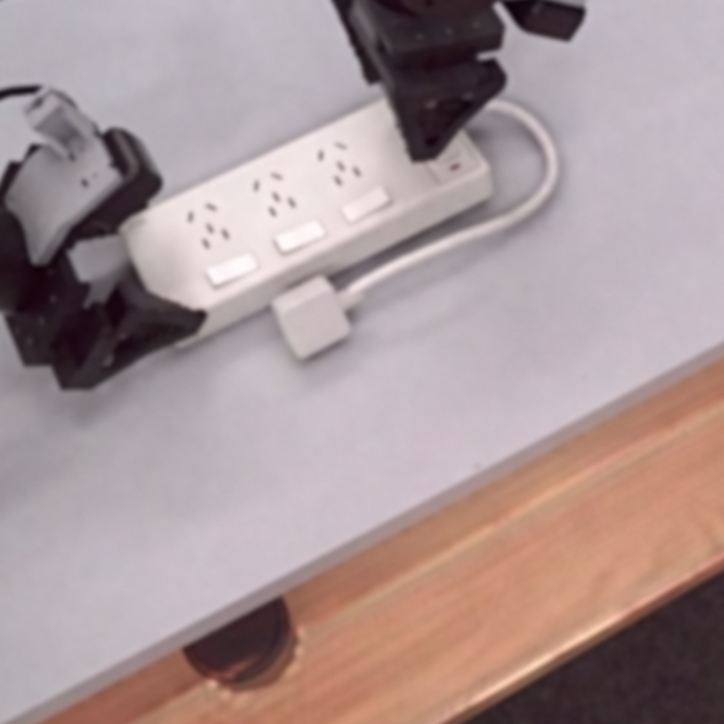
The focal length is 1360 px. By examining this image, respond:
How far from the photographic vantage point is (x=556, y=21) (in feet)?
2.42

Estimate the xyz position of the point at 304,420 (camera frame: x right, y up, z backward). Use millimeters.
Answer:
(-32, -32, -770)

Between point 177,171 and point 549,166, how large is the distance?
0.24m

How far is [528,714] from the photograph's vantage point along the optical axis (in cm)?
127.7

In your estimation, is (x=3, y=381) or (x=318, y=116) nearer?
(x=3, y=381)

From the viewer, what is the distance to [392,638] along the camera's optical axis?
0.72 metres

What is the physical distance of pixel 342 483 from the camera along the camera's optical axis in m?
0.75

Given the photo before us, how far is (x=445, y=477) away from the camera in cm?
74.1

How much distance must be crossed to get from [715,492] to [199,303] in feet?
1.01

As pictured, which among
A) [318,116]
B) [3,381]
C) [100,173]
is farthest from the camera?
[318,116]

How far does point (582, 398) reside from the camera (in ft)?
2.47

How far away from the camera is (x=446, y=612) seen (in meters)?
0.73

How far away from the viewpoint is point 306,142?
83.5 centimetres

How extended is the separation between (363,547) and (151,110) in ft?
1.12

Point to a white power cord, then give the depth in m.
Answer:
(550, 173), 0.822 m

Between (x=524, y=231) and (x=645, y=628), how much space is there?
24.08 inches

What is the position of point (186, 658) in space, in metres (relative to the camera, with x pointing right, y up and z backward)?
(-0.091, -0.154, -0.731)
